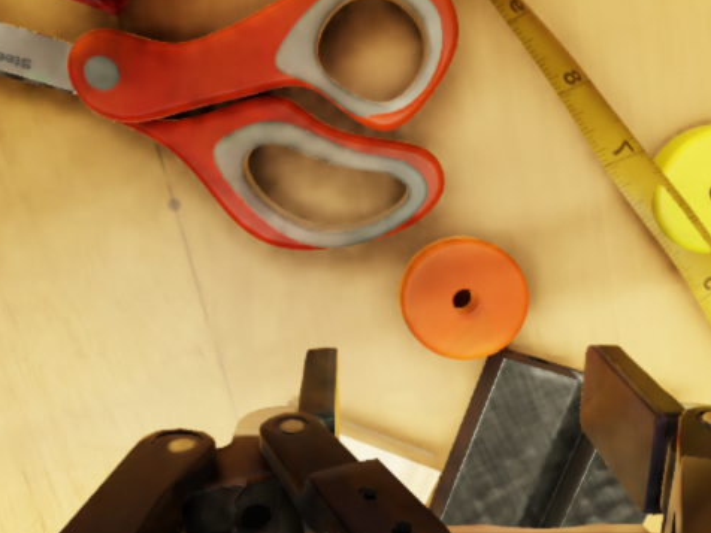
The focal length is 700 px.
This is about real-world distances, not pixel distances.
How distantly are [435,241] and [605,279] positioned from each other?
5.5 cm

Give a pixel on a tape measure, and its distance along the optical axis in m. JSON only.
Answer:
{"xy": [590, 118], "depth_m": 0.204}

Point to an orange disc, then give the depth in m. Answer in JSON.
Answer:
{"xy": [423, 306], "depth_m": 0.211}

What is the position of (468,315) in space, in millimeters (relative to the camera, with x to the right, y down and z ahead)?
(34, 15, 212)

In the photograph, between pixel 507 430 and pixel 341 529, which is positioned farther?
pixel 507 430

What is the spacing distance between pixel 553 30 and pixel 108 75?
125 millimetres

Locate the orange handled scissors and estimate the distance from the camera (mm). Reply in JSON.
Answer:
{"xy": [217, 153], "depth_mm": 198}

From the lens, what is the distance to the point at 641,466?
0.135 metres

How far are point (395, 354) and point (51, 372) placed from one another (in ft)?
0.370

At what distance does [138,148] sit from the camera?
20.9 cm

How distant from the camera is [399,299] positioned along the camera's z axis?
0.704 feet

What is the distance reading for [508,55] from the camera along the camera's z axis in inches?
8.06

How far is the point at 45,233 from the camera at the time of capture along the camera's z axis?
0.215 m

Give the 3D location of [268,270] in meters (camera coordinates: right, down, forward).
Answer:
(-0.027, 0.002, 0.219)

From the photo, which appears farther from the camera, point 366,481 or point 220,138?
point 220,138

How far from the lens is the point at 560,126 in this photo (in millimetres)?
210

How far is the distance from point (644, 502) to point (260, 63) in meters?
0.141

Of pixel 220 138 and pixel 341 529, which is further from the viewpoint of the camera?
pixel 220 138

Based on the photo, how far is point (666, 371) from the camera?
0.229 m

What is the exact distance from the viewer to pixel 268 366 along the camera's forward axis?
8.91 inches
